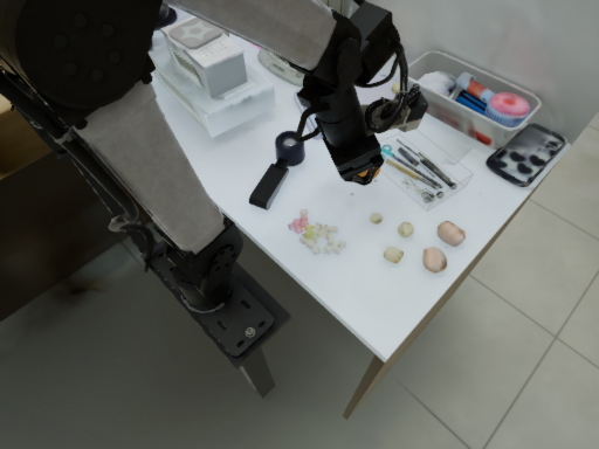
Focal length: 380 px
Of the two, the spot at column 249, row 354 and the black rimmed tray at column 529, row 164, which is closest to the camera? the spot at column 249, row 354
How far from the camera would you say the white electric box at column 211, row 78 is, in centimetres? around 64.0 cm
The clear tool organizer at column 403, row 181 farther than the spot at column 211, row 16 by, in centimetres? around 36.2 cm
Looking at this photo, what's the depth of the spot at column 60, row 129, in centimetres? around 23.9 cm
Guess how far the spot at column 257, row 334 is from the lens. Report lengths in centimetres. around 47.5 cm
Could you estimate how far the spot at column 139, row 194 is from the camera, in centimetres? around 30.0 cm
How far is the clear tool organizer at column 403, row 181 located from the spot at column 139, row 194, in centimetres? around 43.5 cm
